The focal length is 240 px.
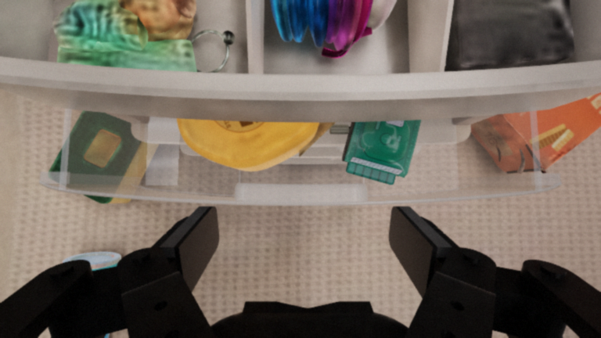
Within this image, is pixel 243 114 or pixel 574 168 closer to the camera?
pixel 243 114

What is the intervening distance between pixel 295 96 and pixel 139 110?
0.201 feet

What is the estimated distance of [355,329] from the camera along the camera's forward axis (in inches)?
2.05

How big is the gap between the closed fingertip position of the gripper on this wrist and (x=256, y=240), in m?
0.167

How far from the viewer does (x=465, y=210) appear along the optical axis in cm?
27.7

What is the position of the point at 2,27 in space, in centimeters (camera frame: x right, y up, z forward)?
(-9.8, 4.6, 8.0)

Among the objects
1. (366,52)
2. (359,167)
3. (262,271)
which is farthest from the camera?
(262,271)

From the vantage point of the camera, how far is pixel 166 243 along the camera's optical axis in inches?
3.29

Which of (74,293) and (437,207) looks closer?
(74,293)

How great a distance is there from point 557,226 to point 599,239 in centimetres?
4.9

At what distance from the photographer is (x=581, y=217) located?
0.912 feet

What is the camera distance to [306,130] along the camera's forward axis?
113mm

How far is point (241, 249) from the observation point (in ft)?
0.900

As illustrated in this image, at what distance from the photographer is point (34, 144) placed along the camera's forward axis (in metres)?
0.282

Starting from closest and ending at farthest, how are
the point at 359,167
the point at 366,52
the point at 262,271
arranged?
the point at 366,52 → the point at 359,167 → the point at 262,271

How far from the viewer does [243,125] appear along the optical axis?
0.369 ft

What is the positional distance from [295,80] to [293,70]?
0.028 meters

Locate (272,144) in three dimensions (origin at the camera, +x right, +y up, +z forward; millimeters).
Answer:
(-13, 11, 112)

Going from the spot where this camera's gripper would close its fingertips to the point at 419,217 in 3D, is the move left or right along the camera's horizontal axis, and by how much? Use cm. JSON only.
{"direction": "right", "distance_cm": 4.8}

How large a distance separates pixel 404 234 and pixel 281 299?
214 millimetres

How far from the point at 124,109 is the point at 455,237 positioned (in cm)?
31.9

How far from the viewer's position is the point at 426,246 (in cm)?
8.5

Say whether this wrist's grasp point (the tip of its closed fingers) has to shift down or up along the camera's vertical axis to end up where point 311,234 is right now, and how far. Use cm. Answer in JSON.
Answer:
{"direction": "down", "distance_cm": 4.8}

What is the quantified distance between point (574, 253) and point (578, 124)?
150mm

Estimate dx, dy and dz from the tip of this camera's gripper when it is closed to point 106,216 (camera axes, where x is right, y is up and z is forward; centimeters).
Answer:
(-22.2, -2.8, 15.0)

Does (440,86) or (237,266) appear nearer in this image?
(440,86)

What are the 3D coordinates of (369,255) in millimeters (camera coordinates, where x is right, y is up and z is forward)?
(78, -97, 274)
